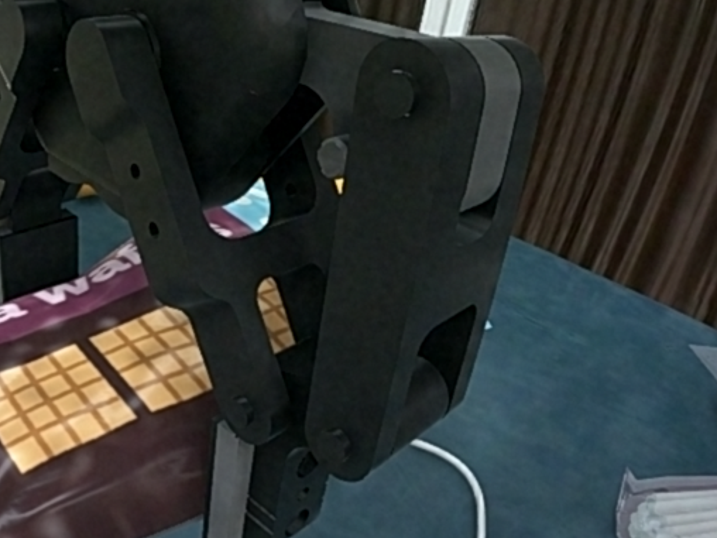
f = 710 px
Is it the case that point (235, 249) lies farther from the camera than point (374, 96)? Yep.
Is it the case that point (137, 322) lies farther from the camera than point (27, 476)? Yep.
What is the Euclidean distance between point (235, 249) and point (71, 366)? In mm, please. Measured in 3D, the distance from point (235, 249) to point (71, 366) is 49mm.
Any idea how far point (298, 523) is from point (27, 476)? In mm, please. A straight line from point (298, 523) to point (27, 476) would be 51mm long.
Between point (17, 110) and point (374, 96), what's the distance? In mm, please. The segment joining point (17, 110) and point (374, 96) has a length of 81mm.
How far back from the lens is point (17, 110)? In mm, please. The estimated depth of point (17, 110) from the camera is 120mm.
